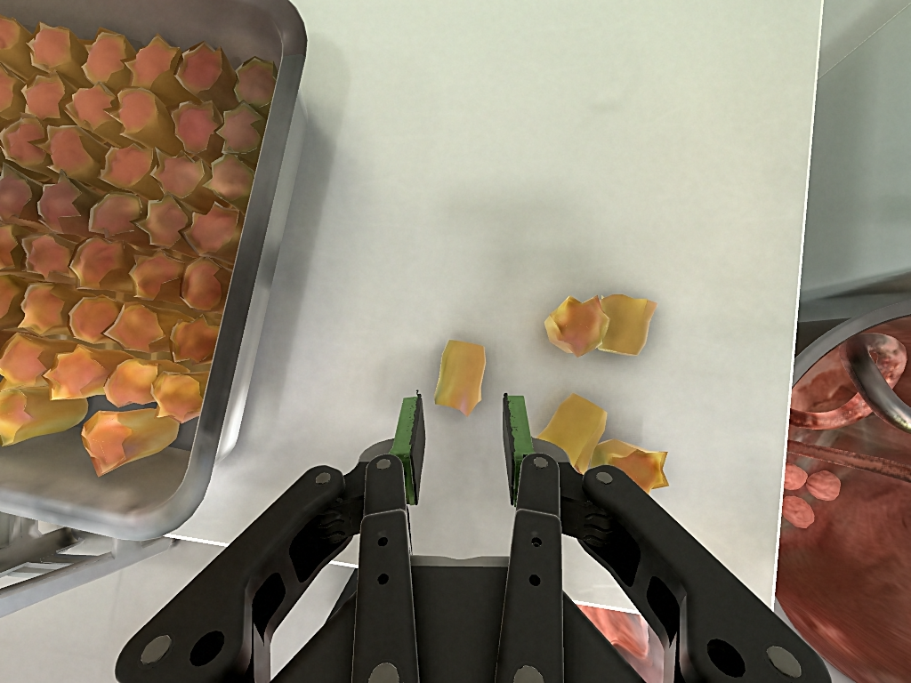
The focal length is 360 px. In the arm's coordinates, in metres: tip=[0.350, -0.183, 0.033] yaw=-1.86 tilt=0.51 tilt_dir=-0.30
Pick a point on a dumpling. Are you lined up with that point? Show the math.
Dumpling: at (464, 358)
Where the gripper would land: (465, 402)
Gap right in the image ≈ 0.001 m
Gap up in the image ≈ 0.025 m
Image right, in the arm's axes = (cos(yaw), sin(yaw)) = (cos(-1.86), sin(-1.86)) = (-0.285, -0.958)
Image up, in the arm's axes = (-sin(yaw), cos(yaw)) = (0.958, -0.285)
Move = gap right · image right + gap up · image up = 0.001 · (-0.285, -0.958) + 0.025 · (0.958, -0.285) = (0.024, -0.008) m
Target = tip + move = (0.350, -0.183) + (0.024, -0.008) = (0.374, -0.191) m
Distance to move = √(0.024² + (-0.008)²) = 0.025 m
Lined up (within 0.02 m)? 0.025 ≥ 0.02, so no
